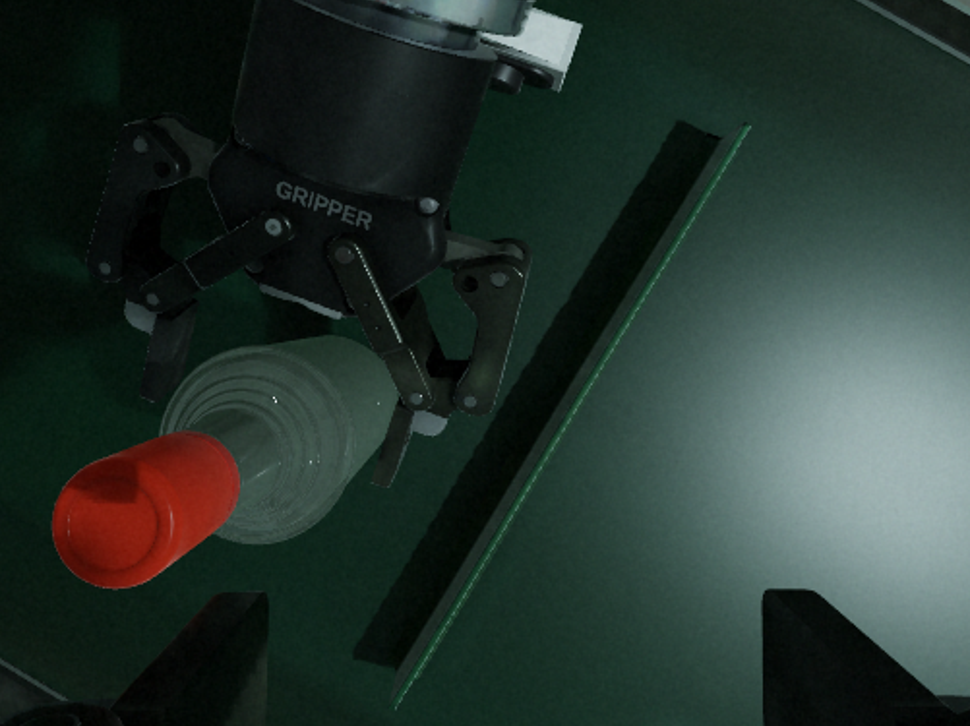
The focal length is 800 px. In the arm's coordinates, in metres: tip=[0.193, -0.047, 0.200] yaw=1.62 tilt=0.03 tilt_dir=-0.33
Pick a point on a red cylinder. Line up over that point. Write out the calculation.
Red cylinder: at (146, 517)
Spot straight below the gripper: (503, 403)
Gap right in the picture: about -0.080 m
Gap up in the picture: about 0.004 m
Picture right, in the arm's axes = (cos(yaw), sin(yaw)) = (cos(1.62), sin(1.62)) = (-0.049, 0.999)
Picture up, in the arm's axes = (-sin(yaw), cos(yaw)) = (-0.999, -0.049)
Move = gap right * picture right + gap up * picture up = -0.080 * (-0.049, 0.999) + 0.004 * (-0.999, -0.049) = (0.000, -0.080) m
Target = tip + move = (0.193, -0.047) + (0.000, -0.080) = (0.193, -0.127) m
Length of the move = sqrt(0.000^2 + (-0.080)^2) = 0.080 m
Lined up already (within 0.02 m)? 0.080 >= 0.02, so no
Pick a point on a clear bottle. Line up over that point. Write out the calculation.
Clear bottle: at (277, 461)
Spot straight below the gripper: (503, 403)
Gap right in the picture: about -0.071 m
Gap up in the picture: about 0.001 m
Picture right, in the arm's axes = (cos(yaw), sin(yaw)) = (cos(1.62), sin(1.62)) = (-0.049, 0.999)
Picture up, in the arm's axes = (-sin(yaw), cos(yaw)) = (-0.999, -0.049)
Move = gap right * picture right + gap up * picture up = -0.071 * (-0.049, 0.999) + 0.001 * (-0.999, -0.049) = (0.002, -0.071) m
Target = tip + move = (0.193, -0.047) + (0.002, -0.071) = (0.195, -0.118) m
Length of the move = sqrt(0.002^2 + (-0.071)^2) = 0.071 m
Lined up already (within 0.02 m)? 0.071 >= 0.02, so no
